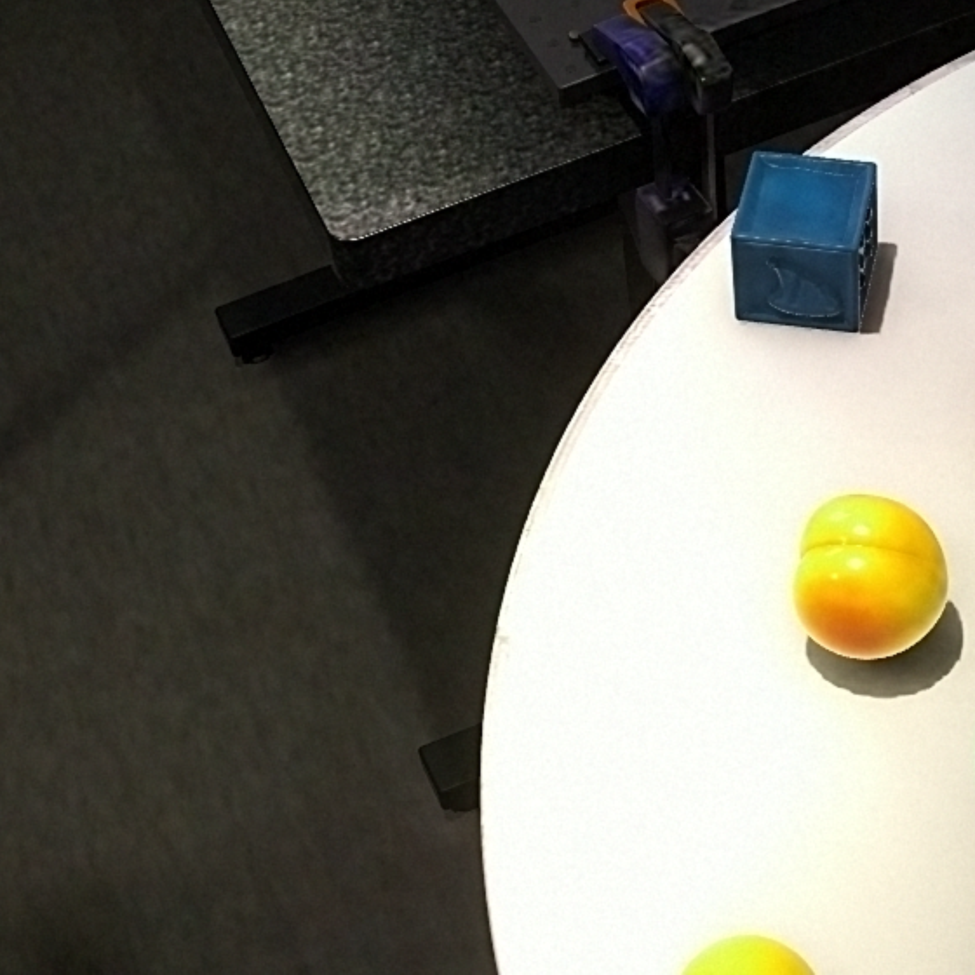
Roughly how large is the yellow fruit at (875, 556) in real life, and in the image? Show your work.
Actual size ≈ 6.2 cm
Edge pixels: (857, 658), (886, 498)
Size in pixels = √((886 − 857)² + (658 − 498)²) = 163 px
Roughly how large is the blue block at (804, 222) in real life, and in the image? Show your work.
Actual size ≈ 7.5 cm
Edge pixels: (794, 325), (812, 156)
Size in pixels = √((812 − 794)² + (325 − 156)²) = 170 px
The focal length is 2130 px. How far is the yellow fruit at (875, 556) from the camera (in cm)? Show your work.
Distance = focal length × actual size ÷ size in pixels = 2130 × 6.2 ÷ 163 = 81.0 cm
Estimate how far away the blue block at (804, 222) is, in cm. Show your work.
Distance = focal length × actual size ÷ size in pixels = 2130 × 7.5 ÷ 170 = 94.0 cm
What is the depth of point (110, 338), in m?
2.573
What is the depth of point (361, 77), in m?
1.234
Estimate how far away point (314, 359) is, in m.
2.484
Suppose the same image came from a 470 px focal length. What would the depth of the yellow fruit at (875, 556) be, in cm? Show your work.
Distance = focal length × actual size ÷ size in pixels = 470 × 6.2 ÷ 163 = 17.9 cm
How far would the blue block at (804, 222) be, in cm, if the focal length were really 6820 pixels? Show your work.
Distance = focal length × actual size ÷ size in pixels = 6820 × 7.5 ÷ 170 = 300.9 cm
